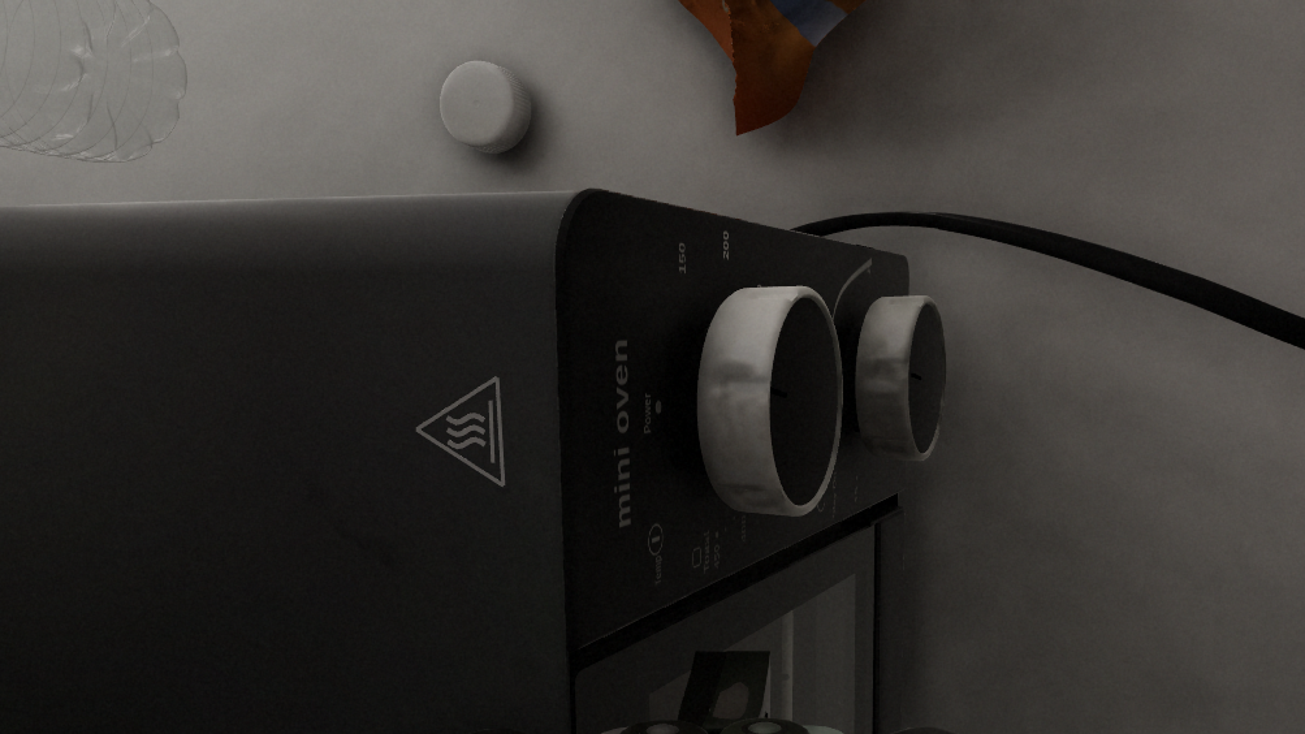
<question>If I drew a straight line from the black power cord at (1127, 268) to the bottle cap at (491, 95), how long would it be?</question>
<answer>21 centimetres</answer>
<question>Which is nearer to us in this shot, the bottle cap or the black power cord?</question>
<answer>The black power cord</answer>
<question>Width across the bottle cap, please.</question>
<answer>3 centimetres</answer>
